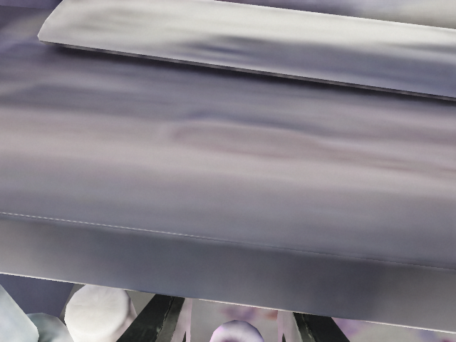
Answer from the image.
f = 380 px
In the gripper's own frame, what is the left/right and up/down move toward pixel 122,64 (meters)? left 0.03 m, then up 0.06 m
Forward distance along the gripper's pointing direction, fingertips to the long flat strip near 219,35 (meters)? roughly 0.02 m
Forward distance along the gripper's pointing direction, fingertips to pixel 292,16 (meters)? roughly 0.03 m
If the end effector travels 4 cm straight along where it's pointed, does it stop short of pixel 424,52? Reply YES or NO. NO
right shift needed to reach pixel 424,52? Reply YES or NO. YES
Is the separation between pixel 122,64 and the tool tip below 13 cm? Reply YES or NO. YES
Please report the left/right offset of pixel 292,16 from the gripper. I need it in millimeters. right 12 mm
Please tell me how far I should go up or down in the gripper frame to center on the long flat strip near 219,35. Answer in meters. up 0.06 m
